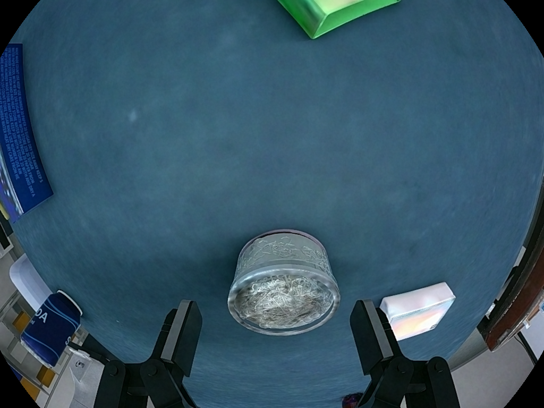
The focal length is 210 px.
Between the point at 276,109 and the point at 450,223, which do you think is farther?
the point at 450,223

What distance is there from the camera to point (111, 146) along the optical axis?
0.102 meters

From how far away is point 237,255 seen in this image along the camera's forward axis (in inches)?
5.21

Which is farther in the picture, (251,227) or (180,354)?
(251,227)

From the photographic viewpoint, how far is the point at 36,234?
0.460 feet

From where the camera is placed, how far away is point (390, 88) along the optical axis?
87mm

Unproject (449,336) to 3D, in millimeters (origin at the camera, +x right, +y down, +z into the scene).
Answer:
(288, 215, 212)

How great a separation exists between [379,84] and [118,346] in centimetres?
46.4

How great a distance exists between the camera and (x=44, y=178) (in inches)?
4.21

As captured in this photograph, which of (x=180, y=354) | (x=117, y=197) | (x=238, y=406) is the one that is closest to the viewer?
(x=180, y=354)

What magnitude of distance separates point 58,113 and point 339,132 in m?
0.193

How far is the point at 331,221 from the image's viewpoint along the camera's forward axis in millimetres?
120

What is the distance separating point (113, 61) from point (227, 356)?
29.4 cm

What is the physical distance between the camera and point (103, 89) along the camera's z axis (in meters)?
0.086

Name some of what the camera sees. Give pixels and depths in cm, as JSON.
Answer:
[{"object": "white small box", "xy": [428, 306], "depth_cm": 13.0}, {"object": "round container", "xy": [274, 241], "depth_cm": 11.3}, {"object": "blue can", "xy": [61, 320], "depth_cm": 15.3}]

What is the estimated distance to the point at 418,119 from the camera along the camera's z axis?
0.303ft

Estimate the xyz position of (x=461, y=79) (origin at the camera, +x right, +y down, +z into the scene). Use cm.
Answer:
(11.7, -7.7, 7.7)

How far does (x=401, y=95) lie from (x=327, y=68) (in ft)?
0.139
